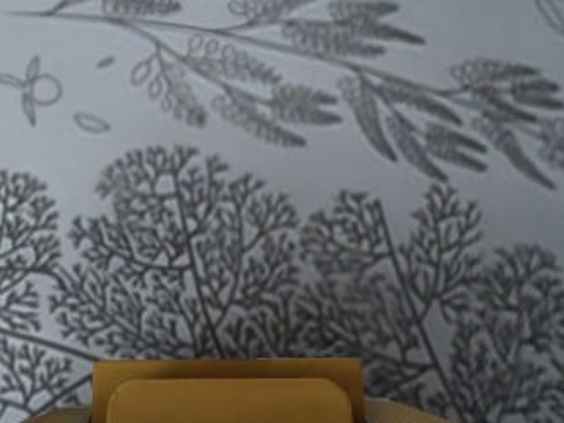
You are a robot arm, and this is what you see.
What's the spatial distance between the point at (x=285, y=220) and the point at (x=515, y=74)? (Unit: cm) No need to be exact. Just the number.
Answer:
5
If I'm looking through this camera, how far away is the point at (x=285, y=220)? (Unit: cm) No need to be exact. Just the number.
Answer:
13
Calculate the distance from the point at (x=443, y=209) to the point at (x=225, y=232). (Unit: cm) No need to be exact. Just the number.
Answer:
4
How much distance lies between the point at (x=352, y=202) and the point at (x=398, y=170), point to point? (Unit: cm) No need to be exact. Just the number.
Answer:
1
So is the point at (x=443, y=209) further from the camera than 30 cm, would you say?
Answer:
no
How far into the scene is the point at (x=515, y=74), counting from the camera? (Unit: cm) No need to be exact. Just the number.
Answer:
14
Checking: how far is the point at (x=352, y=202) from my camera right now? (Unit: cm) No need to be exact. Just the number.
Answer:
13
